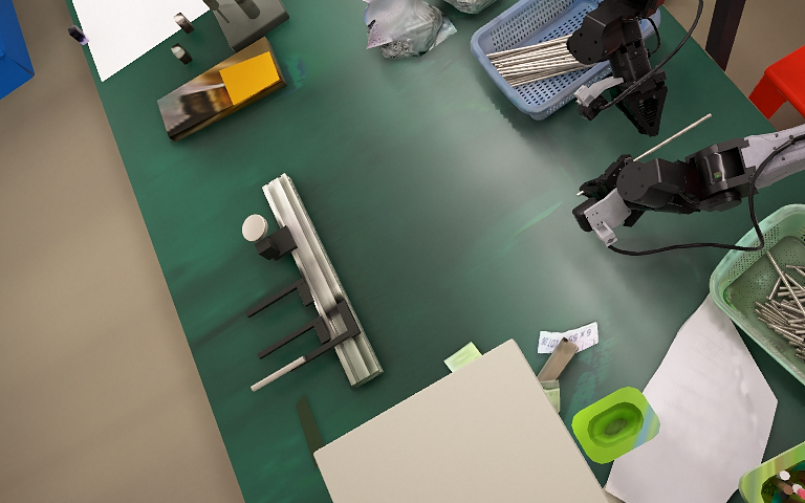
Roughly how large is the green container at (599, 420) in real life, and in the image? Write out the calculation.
Physical size ≈ 10.0 cm
Edges: (580, 444), (650, 405)
Size in the image = √((650 - 580)² + (444 - 405)²) = 80 px
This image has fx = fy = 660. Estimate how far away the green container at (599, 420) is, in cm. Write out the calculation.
Distance from the camera = focal length · physical size / size in the image = 660 · 10.0 / 80 = 82.5 cm
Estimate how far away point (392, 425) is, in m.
0.69
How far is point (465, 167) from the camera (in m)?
1.34
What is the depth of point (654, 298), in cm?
115.7
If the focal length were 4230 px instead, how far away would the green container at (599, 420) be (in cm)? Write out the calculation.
Distance from the camera = focal length · physical size / size in the image = 4230 · 10.0 / 80 = 528.8 cm
